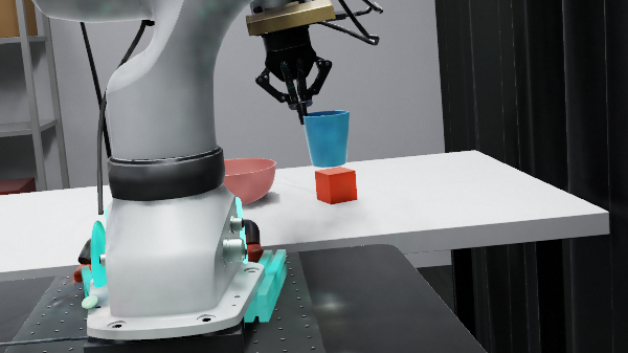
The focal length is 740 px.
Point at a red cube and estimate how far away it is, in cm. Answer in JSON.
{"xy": [326, 179], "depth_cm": 130.6}
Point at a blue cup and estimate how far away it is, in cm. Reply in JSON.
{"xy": [326, 124], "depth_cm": 117.1}
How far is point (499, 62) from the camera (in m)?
2.135
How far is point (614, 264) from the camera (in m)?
1.486
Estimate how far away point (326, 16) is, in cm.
108.6
